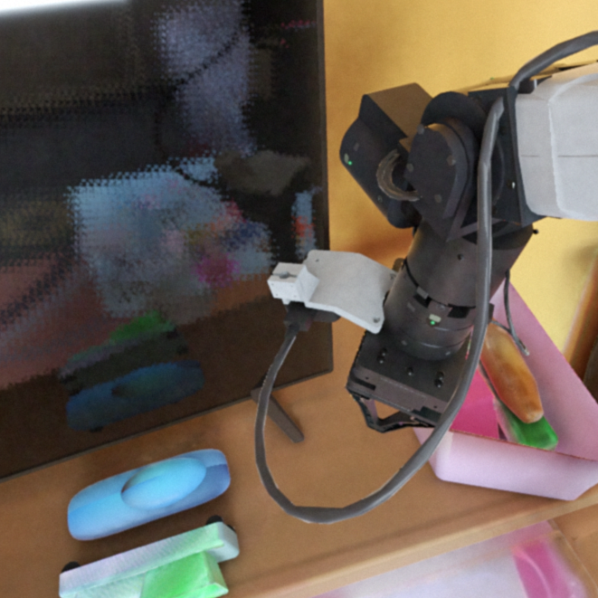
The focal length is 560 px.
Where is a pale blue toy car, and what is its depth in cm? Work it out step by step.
Location: (134, 495)
Edge pixels: (138, 467), (155, 519)
Span in pixels = sqrt((155 - 138)^2 + (519 - 467)^2) = 55 px
Physical span ≈ 4.7 cm
Distance from the camera = focal length * physical span / span in pixels = 560 * 4.7 / 55 = 47.9 cm
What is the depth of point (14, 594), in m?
0.426
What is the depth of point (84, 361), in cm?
43.6
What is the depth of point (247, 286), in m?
0.459
